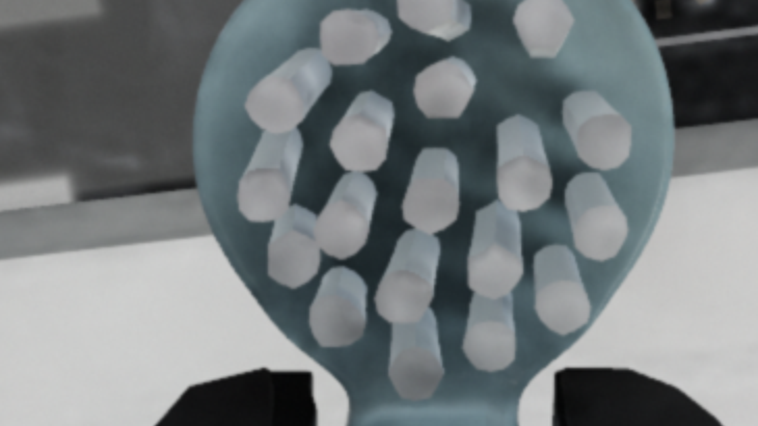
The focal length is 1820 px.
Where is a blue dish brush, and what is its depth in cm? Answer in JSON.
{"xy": [524, 152], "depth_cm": 14.2}
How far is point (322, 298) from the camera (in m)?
0.144
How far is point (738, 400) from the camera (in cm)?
25.6
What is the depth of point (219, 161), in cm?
15.5
